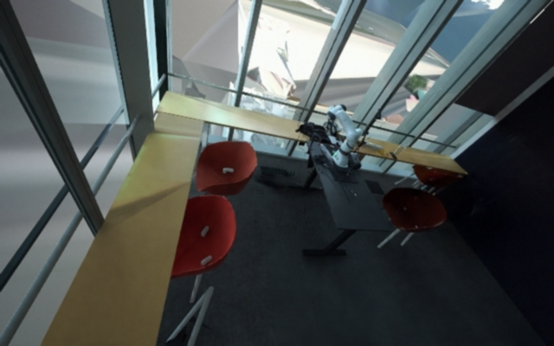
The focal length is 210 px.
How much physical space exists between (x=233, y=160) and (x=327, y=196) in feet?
3.76

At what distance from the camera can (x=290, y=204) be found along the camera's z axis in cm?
288.3

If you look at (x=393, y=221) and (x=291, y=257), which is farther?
(x=393, y=221)

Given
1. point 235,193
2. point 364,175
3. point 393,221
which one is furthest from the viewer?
point 364,175

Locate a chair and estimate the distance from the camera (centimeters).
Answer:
[239,165], 244.5 centimeters

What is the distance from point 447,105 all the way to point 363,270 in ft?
9.01

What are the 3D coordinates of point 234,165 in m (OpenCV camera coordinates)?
(-0.501, -0.086, 2.474)

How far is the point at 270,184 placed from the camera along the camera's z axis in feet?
9.91

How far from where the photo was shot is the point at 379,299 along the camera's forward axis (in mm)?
2340

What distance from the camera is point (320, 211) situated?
2.97m

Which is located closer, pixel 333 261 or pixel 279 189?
pixel 333 261

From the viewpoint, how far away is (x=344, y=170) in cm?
231.9

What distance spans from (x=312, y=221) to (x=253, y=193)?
0.88m

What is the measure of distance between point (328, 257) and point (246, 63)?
2.46 metres

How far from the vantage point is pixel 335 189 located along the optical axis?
2.15m

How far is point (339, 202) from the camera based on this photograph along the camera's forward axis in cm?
203.7

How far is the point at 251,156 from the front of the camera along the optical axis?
7.263ft

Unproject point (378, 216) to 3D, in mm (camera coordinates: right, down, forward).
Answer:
(1000, 430, 2081)
